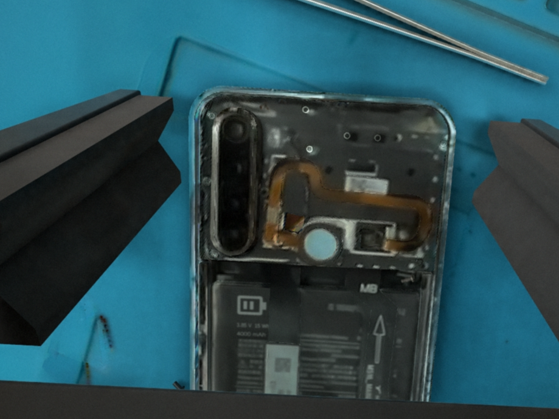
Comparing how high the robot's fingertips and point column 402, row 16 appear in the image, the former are lower.
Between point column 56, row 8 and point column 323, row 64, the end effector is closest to point column 323, row 64.
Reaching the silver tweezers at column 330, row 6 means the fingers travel 0.0 cm left, 3.1 cm up and 1.5 cm forward.
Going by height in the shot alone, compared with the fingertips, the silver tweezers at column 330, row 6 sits higher.
